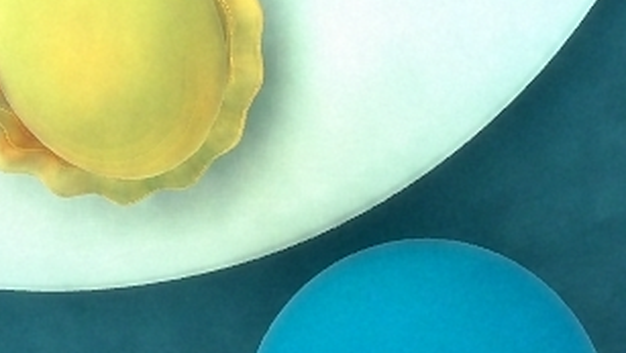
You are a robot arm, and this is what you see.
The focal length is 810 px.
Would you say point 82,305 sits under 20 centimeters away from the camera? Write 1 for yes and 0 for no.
1

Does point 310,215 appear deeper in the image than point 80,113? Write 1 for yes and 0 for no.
1

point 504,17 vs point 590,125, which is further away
point 590,125

